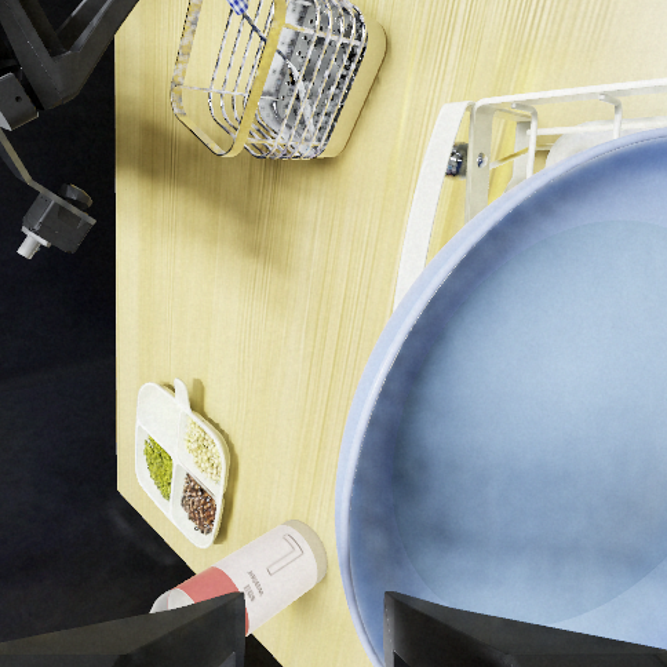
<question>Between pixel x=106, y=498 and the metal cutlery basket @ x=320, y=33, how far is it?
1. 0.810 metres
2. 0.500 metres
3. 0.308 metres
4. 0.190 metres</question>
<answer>1. 0.810 metres</answer>
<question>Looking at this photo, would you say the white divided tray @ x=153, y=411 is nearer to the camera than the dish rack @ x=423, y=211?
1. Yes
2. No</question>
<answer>2. No</answer>
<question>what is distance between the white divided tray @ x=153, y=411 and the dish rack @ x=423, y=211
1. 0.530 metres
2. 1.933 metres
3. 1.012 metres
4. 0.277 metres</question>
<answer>1. 0.530 metres</answer>
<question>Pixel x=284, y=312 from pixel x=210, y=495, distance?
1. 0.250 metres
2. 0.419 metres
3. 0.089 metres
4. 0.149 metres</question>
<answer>1. 0.250 metres</answer>
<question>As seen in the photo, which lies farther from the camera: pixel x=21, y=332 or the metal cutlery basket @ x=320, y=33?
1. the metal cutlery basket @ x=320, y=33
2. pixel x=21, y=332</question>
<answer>2. pixel x=21, y=332</answer>
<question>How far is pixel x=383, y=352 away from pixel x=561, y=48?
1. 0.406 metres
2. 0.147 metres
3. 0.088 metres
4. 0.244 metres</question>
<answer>4. 0.244 metres</answer>
